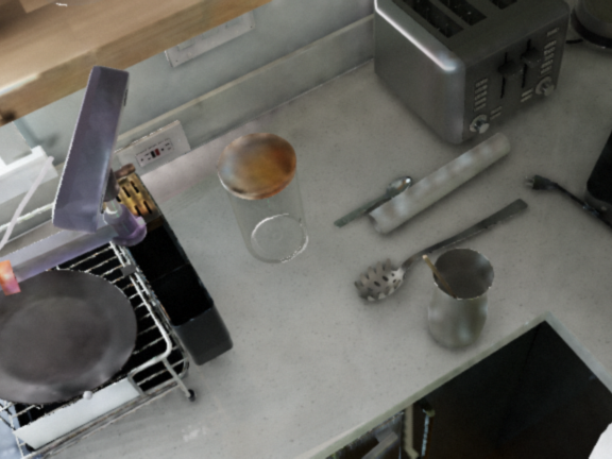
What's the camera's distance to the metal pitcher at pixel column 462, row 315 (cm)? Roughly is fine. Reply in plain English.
Close to 94 cm.
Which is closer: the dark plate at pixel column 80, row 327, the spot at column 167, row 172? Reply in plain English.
The dark plate at pixel column 80, row 327, I think.
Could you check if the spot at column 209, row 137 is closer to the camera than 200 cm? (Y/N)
Y
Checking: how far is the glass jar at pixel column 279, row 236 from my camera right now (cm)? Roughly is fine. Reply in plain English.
108 cm or so.
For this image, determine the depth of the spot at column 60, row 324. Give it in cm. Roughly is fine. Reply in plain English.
The camera is 97 cm from the spot at column 60, row 324.
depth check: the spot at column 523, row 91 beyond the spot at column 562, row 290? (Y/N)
Y
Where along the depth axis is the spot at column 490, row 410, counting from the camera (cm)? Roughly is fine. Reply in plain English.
Roughly 139 cm from the viewpoint.
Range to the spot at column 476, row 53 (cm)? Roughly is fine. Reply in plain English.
It's 110 cm away.
